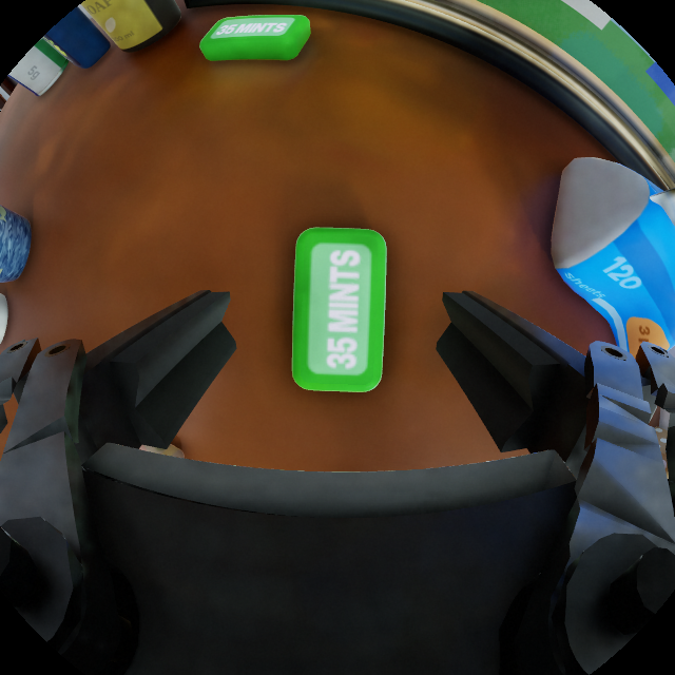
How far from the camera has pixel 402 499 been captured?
22 mm

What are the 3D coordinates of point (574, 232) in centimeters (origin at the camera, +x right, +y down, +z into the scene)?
(13.8, -6.1, 12.2)

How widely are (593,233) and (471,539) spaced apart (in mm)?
173

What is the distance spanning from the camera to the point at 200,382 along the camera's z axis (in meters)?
0.073

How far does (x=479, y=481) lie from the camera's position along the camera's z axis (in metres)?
0.023

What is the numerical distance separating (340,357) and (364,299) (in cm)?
3.0

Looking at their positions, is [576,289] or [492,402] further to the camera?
[576,289]

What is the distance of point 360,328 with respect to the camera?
13.6cm

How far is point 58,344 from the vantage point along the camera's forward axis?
3.8 cm

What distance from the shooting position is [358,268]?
13.4 centimetres

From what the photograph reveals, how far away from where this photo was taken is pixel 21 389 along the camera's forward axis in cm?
3.4

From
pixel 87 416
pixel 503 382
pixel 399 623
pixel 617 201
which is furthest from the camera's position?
pixel 617 201

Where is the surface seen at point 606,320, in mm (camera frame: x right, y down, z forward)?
(208, -13, 156)

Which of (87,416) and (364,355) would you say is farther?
(364,355)

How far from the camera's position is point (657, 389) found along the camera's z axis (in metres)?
0.026

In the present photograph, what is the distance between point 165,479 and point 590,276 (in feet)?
0.665

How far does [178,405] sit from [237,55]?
0.242 metres
